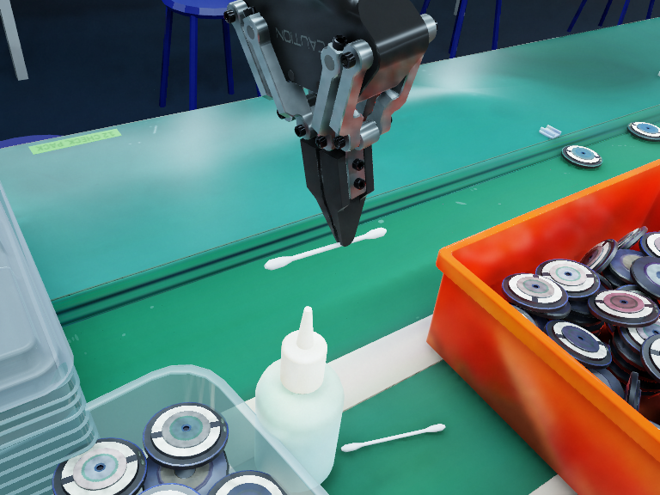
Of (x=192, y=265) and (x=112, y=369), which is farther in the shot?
(x=192, y=265)

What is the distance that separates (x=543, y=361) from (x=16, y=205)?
494 mm

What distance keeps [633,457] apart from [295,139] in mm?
506

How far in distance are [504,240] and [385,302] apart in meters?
0.117

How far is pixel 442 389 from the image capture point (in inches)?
17.74

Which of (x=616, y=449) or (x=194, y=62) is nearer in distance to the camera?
(x=616, y=449)

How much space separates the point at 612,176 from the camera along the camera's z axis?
726 millimetres

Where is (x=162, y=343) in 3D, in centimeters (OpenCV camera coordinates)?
(-13.0, 7.4, 46.3)

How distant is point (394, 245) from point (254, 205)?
0.486 ft

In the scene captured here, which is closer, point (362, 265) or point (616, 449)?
point (616, 449)

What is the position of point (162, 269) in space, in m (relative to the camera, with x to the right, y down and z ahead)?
(-0.148, 0.019, 0.527)

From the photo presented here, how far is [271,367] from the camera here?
351mm

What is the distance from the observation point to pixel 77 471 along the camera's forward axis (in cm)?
33.1

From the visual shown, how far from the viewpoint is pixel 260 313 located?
1.630 ft

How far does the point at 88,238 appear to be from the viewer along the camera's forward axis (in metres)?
0.549

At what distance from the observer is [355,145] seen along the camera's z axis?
24.2 cm

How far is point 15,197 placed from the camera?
0.587m
